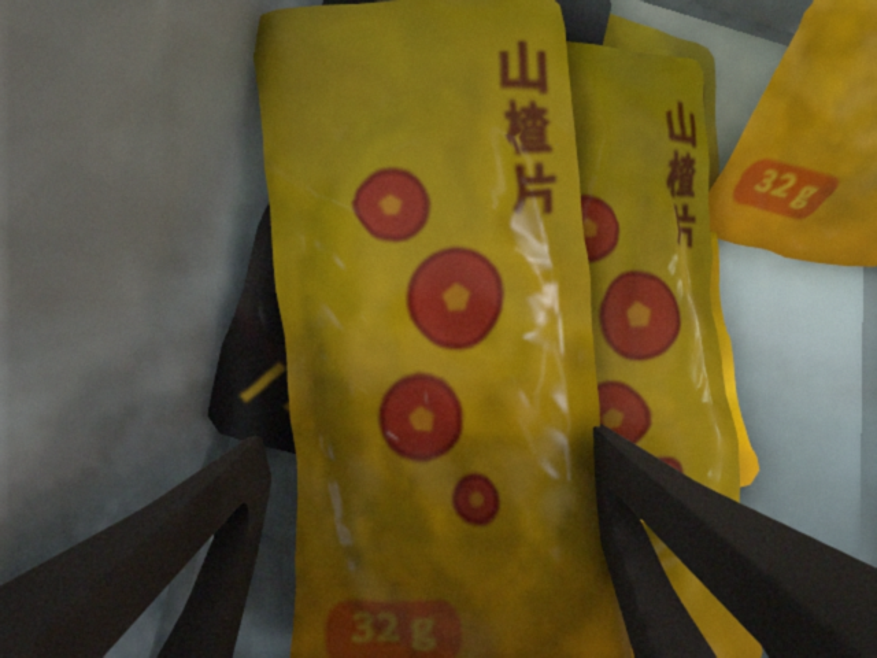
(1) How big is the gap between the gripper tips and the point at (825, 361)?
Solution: 14.2 centimetres
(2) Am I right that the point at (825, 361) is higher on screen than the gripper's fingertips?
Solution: yes
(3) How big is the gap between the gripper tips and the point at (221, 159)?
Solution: 8.4 centimetres
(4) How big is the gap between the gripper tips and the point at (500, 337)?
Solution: 3.2 centimetres
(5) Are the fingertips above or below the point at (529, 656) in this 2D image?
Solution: above
